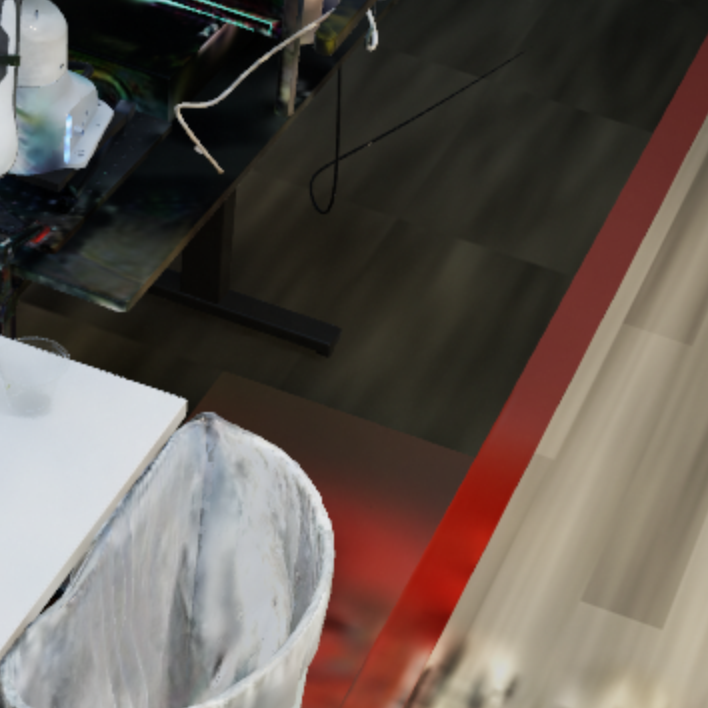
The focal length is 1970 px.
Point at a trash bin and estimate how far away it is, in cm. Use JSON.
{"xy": [135, 697], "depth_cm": 265.5}
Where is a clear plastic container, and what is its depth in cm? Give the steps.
Pixel: (27, 403)
Endpoints: (10, 409), (41, 338)
Size in the image = √((41 − 10)² + (409 − 338)²) = 77 px
Actual size ≈ 10.1 cm
Depth = focal length × actual size ÷ size in the image = 1970 × 10.1 ÷ 77 = 258.4 cm
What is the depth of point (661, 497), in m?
3.693
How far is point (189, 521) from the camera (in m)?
2.710
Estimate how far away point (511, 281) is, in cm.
412.0
